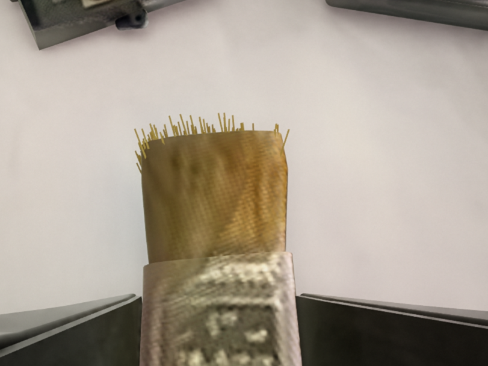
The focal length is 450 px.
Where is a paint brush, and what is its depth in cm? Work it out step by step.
Position in the image: (207, 263)
Endpoints: (142, 278), (294, 278)
Span in the image = 294 − 142 = 152 px
True span ≈ 3.0 cm
Depth = focal length × true span ÷ span in the image = 450 × 3.0 ÷ 152 = 8.9 cm
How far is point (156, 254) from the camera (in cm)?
9.1
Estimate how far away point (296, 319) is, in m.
0.09
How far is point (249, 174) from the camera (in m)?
0.10
